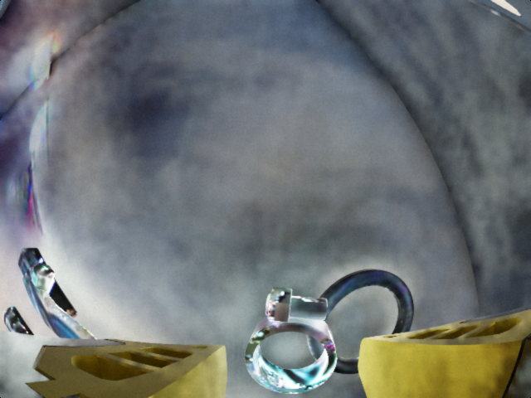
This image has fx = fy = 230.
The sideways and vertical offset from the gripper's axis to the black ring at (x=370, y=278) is 29 millimetres right and 25 millimetres up.
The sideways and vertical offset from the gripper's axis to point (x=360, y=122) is 30 millimetres right and 88 millimetres up.
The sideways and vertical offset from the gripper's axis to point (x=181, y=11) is 60 millimetres left and 166 millimetres up.
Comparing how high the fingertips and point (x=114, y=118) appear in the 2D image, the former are lower.
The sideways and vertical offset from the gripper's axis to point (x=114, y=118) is 82 millimetres left and 94 millimetres up.
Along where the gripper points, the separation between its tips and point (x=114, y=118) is 13 millimetres.
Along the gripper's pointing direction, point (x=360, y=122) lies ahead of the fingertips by 13 millimetres.
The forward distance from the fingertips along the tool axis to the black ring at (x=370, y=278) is 10 millimetres.
